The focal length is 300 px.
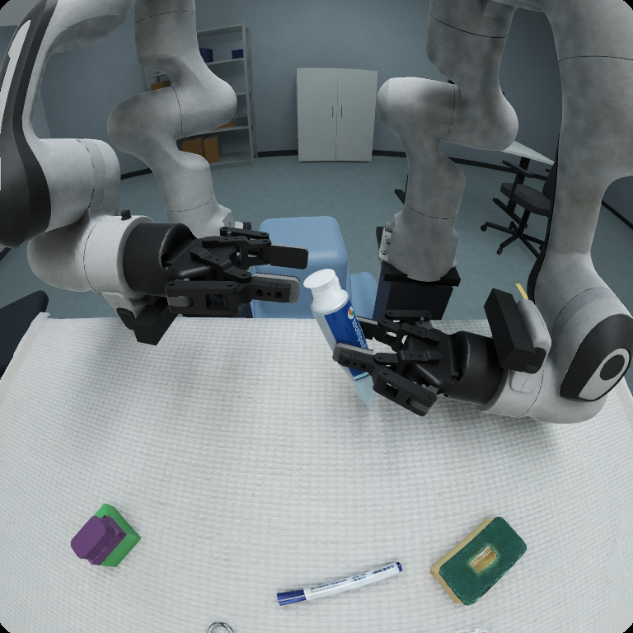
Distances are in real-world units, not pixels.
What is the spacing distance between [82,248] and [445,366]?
0.384 metres

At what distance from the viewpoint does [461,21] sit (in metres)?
0.207

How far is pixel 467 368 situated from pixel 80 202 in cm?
41.3

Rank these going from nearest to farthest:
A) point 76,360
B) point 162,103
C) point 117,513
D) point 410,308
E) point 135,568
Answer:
point 135,568 < point 117,513 < point 162,103 < point 76,360 < point 410,308

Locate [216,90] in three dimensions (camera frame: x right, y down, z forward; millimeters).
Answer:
(-180, -408, 421)

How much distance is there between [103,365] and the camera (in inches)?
17.75

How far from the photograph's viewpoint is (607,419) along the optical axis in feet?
1.167

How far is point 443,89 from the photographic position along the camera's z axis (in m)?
0.362

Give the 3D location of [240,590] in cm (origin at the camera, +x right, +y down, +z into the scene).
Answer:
(-8.6, 31.0, 23.7)

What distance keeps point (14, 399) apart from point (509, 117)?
3.411 feet

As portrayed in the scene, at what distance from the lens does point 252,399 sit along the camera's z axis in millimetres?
423

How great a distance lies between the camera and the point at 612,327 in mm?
182

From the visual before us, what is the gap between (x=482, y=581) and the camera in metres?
0.209

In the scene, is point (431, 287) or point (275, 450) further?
point (431, 287)

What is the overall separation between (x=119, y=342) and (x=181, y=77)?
1.621 ft

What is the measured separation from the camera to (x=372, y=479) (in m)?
0.341

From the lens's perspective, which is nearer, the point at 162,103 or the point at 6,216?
the point at 6,216

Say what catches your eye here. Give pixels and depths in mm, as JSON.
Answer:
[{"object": "toothpaste tube", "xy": [325, 311], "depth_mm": 274}, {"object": "purple toy block", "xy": [85, 541], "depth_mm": 196}]
